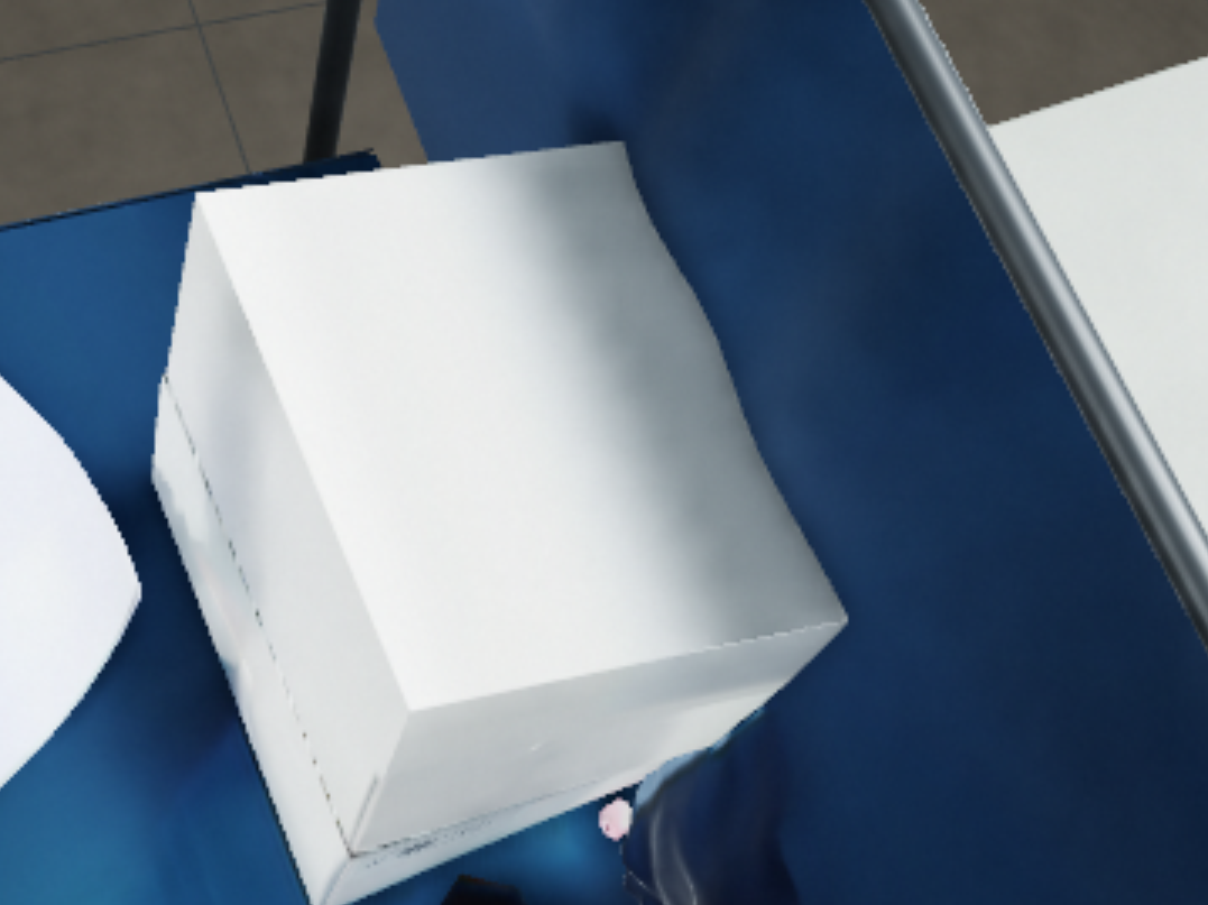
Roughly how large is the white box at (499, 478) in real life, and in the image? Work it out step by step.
True size ≈ 28.4 cm
Opposite edges: (382, 172), (613, 773)
Apparent size = √((613 - 382)² + (773 - 172)²) = 644 px
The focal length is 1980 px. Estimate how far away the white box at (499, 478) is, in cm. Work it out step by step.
Depth = focal length · true size / apparent size = 1980 · 28.4 / 644 = 87.3 cm
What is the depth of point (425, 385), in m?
0.84
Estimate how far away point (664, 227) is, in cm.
88.6
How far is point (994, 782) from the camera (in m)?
0.74
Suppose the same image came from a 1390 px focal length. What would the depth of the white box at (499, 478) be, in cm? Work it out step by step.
Depth = focal length · true size / apparent size = 1390 · 28.4 / 644 = 61.3 cm
